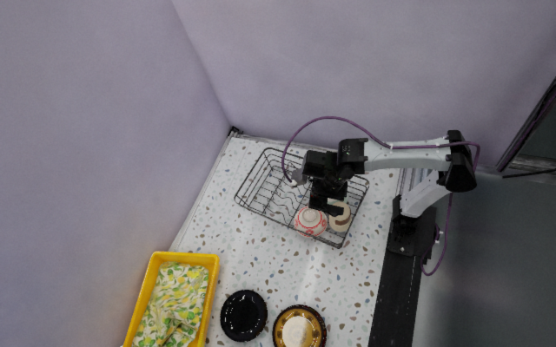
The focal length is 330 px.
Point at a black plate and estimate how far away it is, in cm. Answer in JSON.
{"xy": [244, 313], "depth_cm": 103.7}
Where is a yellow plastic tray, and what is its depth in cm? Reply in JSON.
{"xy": [208, 258], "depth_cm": 111.1}
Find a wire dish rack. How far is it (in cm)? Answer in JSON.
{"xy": [327, 242], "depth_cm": 100.0}
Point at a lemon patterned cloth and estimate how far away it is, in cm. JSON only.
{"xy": [171, 303], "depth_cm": 102.3}
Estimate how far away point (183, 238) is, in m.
1.220
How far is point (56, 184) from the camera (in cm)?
75.2
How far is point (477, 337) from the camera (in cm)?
89.5
